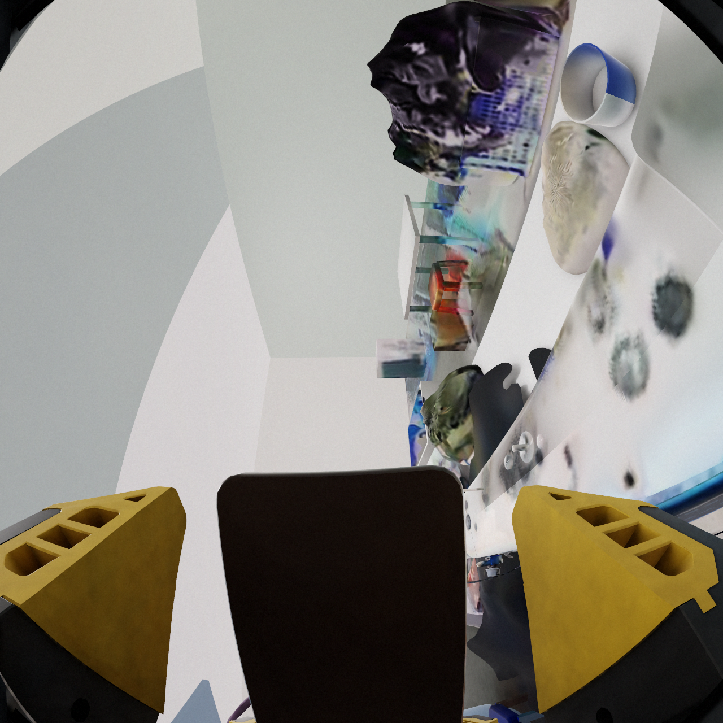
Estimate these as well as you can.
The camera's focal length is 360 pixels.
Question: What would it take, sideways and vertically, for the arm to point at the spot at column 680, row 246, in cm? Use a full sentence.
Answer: The sideways and vertical offset from the gripper's axis to the spot at column 680, row 246 is 12.3cm right and 7.5cm up.

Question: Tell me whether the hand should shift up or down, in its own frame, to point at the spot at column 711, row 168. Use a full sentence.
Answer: To aim directly at the spot at column 711, row 168, the end effector must shift, in its own frame, up.

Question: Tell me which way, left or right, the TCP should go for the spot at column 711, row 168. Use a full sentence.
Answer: The spot at column 711, row 168 is positioned to the gripper's right.

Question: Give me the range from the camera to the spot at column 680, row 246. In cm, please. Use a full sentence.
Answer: The image puts the spot at column 680, row 246 at a depth of 9.0cm.

